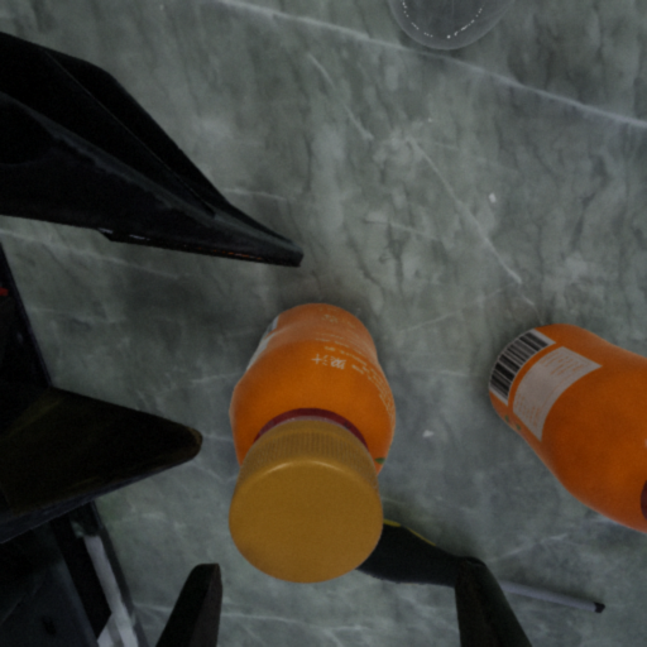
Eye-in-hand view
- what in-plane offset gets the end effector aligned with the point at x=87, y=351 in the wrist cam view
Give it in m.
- left by 0.135 m, then up by 0.020 m
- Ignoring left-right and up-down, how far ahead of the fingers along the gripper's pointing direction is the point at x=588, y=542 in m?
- about 0.126 m
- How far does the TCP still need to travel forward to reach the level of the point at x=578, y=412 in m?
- about 0.057 m
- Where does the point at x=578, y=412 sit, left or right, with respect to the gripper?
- right
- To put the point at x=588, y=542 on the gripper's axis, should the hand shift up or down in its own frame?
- down
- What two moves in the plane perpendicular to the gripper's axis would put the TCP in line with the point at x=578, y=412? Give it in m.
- right by 0.093 m, then up by 0.021 m
